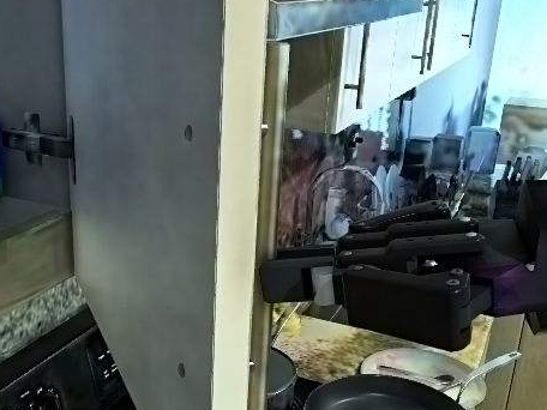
Does the cabinet door seen at 203,324 or the spot at pixel 156,338 sit farther from the camera?
The spot at pixel 156,338.
Find the depth of the spot at pixel 383,317.
13 inches.
Which is at less depth: the spot at pixel 336,336 or the spot at pixel 392,278?
The spot at pixel 392,278.
Estimate depth: the spot at pixel 168,20.
14 inches.
